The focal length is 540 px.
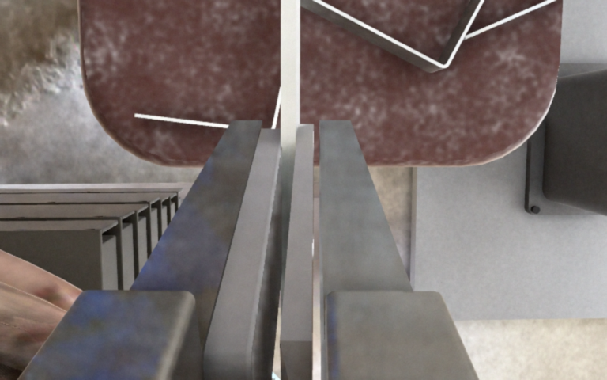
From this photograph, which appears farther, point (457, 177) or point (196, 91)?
point (457, 177)

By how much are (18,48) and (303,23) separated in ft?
1.76

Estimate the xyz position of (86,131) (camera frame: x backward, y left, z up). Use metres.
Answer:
(-0.718, 0.286, 0.077)

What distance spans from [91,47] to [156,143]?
66 mm

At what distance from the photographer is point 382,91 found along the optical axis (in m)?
0.33

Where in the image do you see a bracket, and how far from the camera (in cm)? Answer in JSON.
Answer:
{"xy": [427, 65], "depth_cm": 30.8}

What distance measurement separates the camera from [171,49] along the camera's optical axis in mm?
319

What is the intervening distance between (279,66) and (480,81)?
122mm

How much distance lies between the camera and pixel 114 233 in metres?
0.39

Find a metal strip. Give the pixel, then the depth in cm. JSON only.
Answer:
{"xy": [213, 124], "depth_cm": 30.8}

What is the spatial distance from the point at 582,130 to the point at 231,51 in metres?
0.46

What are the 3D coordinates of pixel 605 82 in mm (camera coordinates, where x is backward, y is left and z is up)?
(-571, -316, 112)

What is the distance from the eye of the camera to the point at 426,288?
729 mm

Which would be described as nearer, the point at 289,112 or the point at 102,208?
the point at 289,112

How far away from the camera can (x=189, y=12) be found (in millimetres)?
317

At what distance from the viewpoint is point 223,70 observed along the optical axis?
1.056 feet

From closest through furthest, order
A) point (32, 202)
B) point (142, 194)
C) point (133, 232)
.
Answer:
point (133, 232), point (32, 202), point (142, 194)

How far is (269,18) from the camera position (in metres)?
0.32

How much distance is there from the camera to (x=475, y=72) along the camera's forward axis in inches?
12.96
